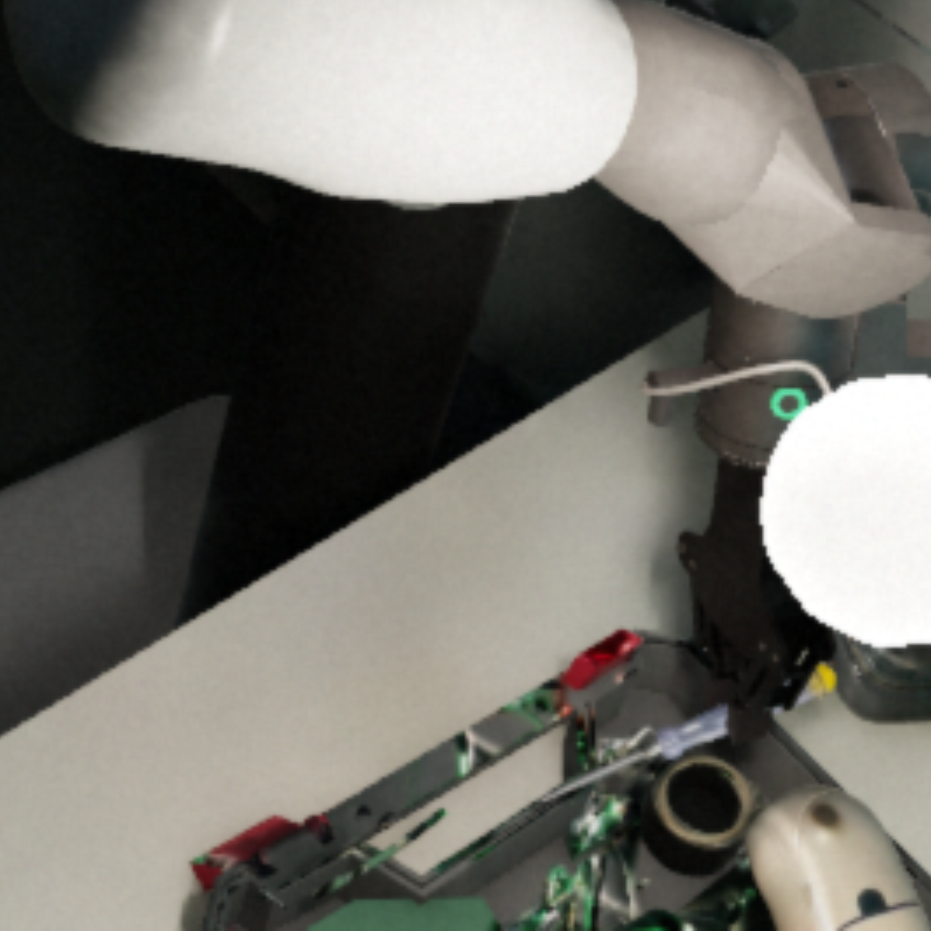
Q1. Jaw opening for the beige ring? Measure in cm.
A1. 4.9 centimeters.

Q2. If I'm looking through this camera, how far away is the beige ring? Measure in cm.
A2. 100.7 centimeters.

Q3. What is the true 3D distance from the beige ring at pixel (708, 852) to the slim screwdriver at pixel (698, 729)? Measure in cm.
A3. 8.2 centimeters.

